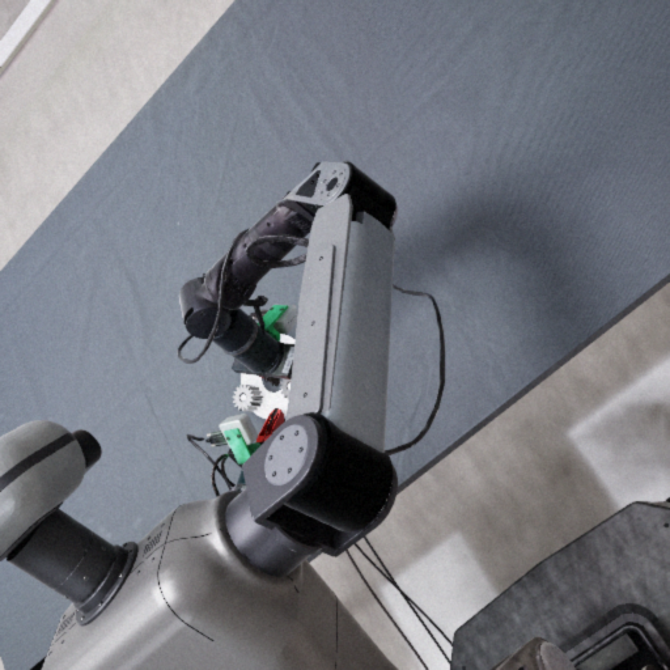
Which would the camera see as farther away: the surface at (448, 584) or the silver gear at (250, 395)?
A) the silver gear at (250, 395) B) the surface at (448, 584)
B
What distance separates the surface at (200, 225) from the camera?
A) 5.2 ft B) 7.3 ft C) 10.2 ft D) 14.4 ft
A
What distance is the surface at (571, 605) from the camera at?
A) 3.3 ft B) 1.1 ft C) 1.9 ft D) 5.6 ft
D
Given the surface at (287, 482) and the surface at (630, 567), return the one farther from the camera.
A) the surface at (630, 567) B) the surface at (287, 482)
A
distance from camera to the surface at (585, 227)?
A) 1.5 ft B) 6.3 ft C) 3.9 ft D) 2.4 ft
C
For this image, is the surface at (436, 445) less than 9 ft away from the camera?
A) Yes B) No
A
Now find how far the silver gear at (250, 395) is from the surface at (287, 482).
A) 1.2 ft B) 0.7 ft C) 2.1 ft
C
